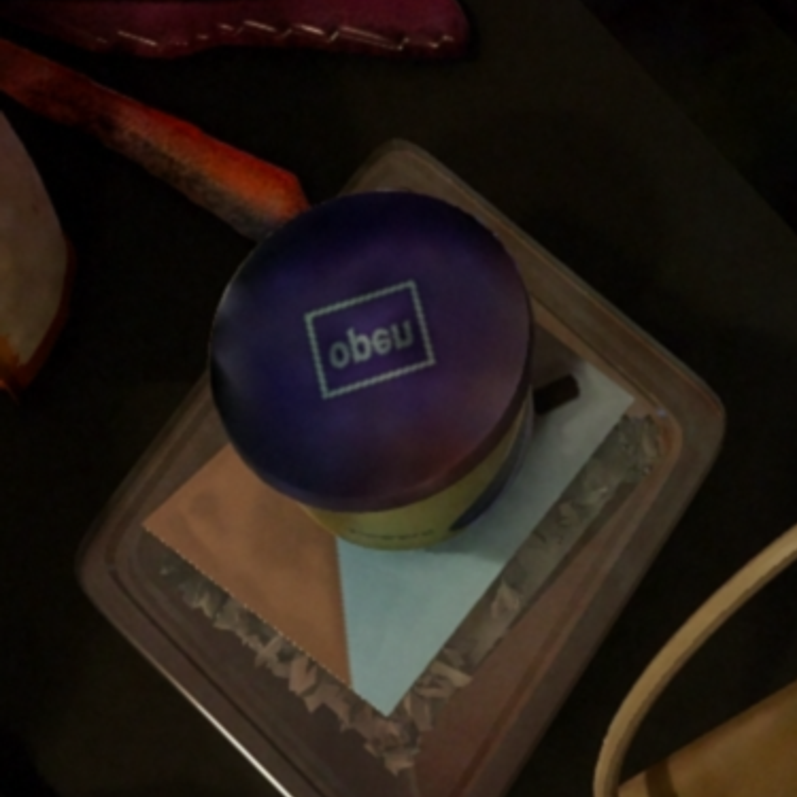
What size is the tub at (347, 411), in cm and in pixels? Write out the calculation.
Actual size ≈ 9.4 cm
Edge pixels: (221, 427), (522, 276)
Apparent size = √((522 − 221)² + (427 − 276)²) = 337 px
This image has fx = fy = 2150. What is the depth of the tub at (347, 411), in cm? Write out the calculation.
Depth = focal length × actual size / apparent size = 2150 × 9.4 / 337 = 60.0 cm
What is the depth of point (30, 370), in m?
0.743
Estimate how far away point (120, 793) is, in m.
0.680
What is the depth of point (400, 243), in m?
0.617
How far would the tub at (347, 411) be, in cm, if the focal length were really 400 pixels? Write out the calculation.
Depth = focal length × actual size / apparent size = 400 × 9.4 / 337 = 11.2 cm
